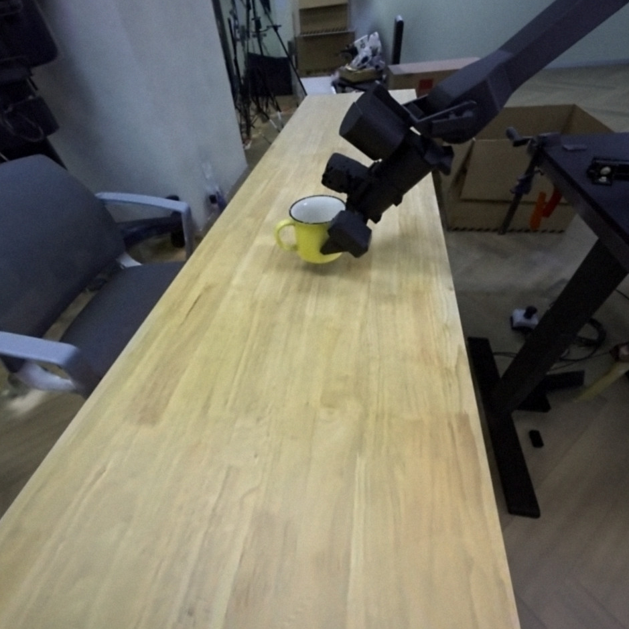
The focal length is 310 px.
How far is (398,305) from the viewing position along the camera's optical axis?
1.655ft

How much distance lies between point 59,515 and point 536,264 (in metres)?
1.930

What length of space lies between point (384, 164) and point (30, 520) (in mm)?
588

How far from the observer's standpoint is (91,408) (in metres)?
0.412

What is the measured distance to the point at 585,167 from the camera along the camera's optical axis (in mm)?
624

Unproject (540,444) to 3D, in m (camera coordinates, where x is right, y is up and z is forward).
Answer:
(0.694, -0.397, 0.986)

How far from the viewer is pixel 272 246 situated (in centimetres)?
64.0

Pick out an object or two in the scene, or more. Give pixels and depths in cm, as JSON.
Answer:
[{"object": "yellow mug", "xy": [311, 231], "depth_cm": 49.1}]

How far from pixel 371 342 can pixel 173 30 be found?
200.8cm

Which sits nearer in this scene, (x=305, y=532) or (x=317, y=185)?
(x=305, y=532)

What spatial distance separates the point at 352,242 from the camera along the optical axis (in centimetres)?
42.2

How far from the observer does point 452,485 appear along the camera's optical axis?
1.079 feet

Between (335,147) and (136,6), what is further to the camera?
(136,6)

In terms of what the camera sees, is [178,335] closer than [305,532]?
No

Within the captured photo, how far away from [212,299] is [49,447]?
42.00 inches

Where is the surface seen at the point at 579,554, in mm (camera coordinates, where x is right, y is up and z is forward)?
(676, -611, 830)

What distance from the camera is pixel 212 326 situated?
0.498 m

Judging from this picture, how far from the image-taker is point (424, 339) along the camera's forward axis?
45.6 cm
